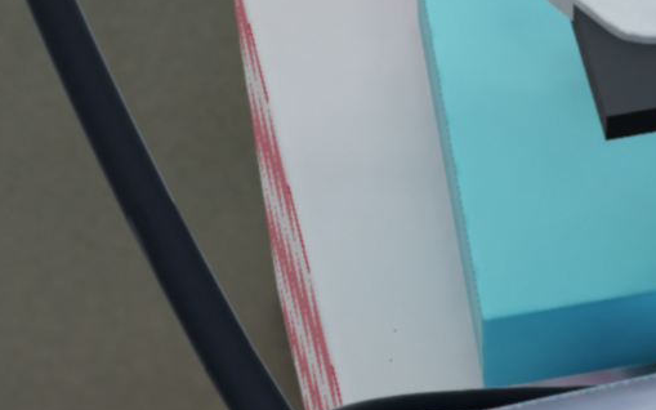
What's the depth to the spot at pixel (x=384, y=312)? Reply in plain English.
Approximately 38.1 inches.
What's the depth to the spot at pixel (x=514, y=261)? Reply in plain English.
Approximately 36.0 inches.
What's the depth to the spot at pixel (x=516, y=228)? Reply in plain English.
Approximately 36.4 inches.
What's the depth to the spot at pixel (x=455, y=257)? Reply in plain English.
Approximately 38.6 inches.
